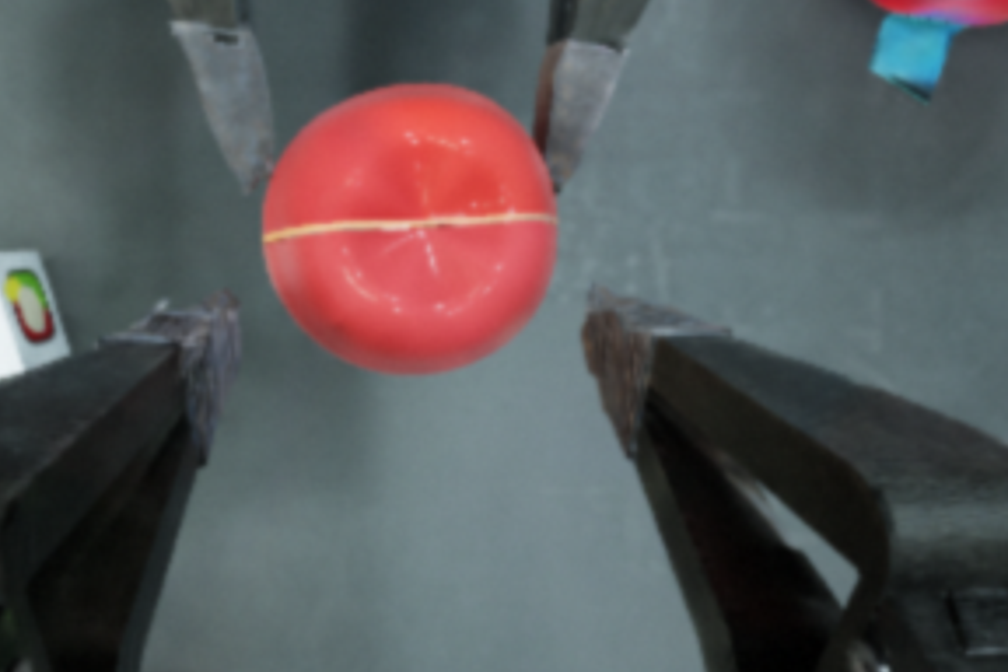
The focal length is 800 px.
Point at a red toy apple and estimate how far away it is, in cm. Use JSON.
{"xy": [474, 145], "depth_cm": 12.5}
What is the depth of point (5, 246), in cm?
27.1
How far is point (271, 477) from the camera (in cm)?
27.5
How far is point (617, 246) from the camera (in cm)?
27.6
